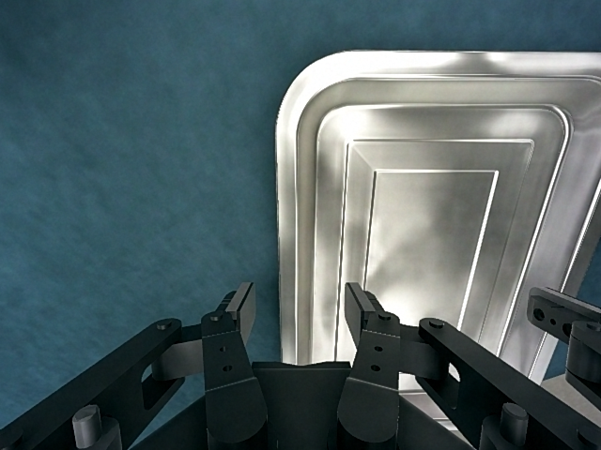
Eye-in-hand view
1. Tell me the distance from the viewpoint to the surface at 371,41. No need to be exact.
approx. 14cm
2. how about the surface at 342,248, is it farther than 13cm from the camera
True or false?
true
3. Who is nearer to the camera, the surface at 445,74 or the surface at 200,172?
the surface at 445,74
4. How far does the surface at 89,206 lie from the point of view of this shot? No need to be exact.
approx. 17cm
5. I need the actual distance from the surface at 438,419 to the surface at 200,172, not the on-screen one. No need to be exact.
approx. 25cm
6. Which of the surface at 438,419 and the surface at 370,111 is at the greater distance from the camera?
the surface at 438,419
